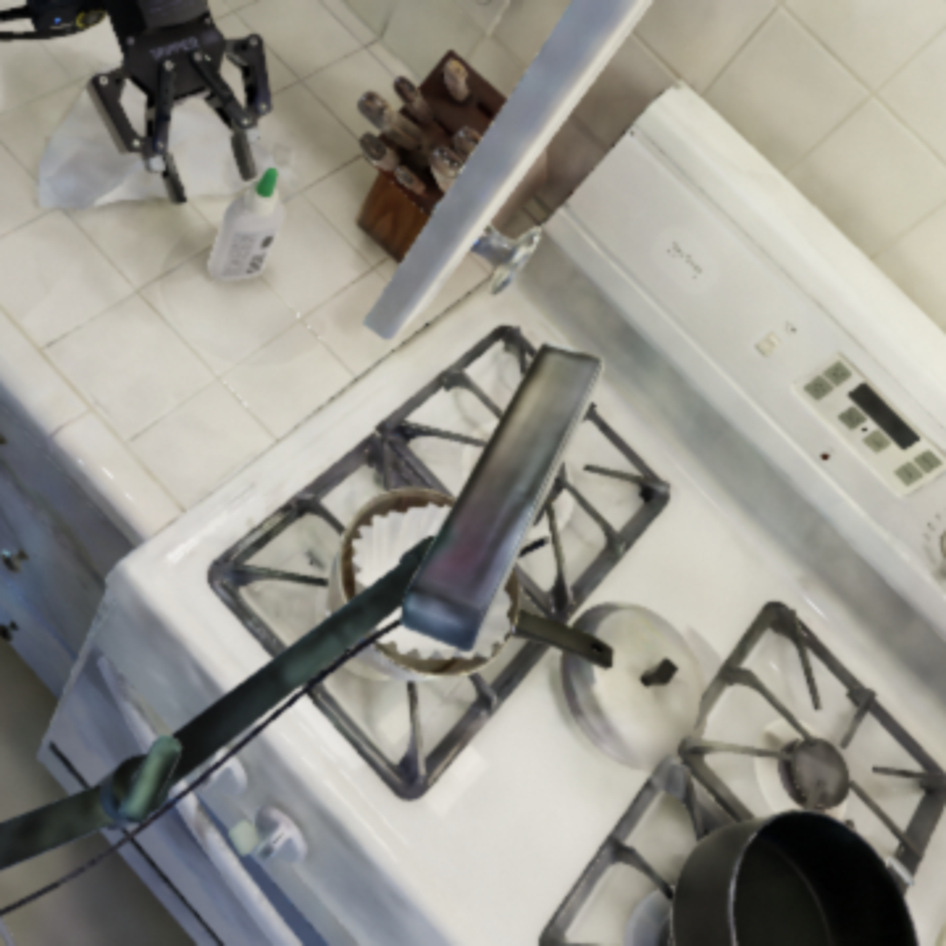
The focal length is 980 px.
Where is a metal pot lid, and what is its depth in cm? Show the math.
Location: (663, 666)
Endpoints: (605, 602), (659, 762)
Span in the image = sqrt((659 - 605)^2 + (762 - 602)^2) = 169 px
Real span: about 15.4 cm
Distance = focal length * real span / span in the image = 980 * 15.4 / 169 = 89.3 cm
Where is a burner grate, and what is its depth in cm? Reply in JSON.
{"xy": [232, 566], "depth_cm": 80.9}
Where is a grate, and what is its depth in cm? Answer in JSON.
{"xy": [865, 697], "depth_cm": 99.0}
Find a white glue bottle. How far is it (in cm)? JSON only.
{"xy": [235, 245], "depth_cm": 89.3}
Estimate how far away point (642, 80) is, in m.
0.965
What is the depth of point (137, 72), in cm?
72.8
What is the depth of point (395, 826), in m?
0.790
